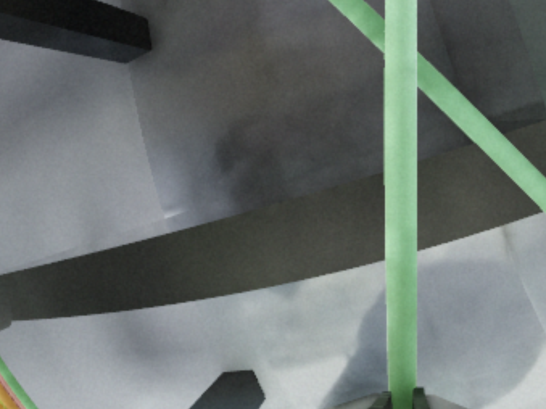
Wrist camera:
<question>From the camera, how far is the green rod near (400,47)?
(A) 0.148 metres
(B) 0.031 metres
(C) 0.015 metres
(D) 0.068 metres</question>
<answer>D</answer>
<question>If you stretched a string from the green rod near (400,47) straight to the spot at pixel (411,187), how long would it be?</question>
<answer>0.025 metres</answer>
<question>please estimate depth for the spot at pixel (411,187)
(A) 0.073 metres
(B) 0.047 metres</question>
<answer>A</answer>
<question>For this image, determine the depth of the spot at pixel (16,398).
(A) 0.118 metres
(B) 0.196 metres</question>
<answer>B</answer>
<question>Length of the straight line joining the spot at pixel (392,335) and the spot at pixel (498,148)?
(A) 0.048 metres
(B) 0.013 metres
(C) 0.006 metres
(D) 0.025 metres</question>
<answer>A</answer>
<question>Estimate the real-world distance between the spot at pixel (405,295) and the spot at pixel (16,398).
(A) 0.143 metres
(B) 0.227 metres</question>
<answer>B</answer>
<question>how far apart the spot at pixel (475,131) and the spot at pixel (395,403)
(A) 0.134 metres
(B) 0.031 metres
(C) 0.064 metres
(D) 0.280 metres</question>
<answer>C</answer>
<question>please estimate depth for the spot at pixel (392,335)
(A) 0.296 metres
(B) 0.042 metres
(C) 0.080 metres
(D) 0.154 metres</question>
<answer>C</answer>
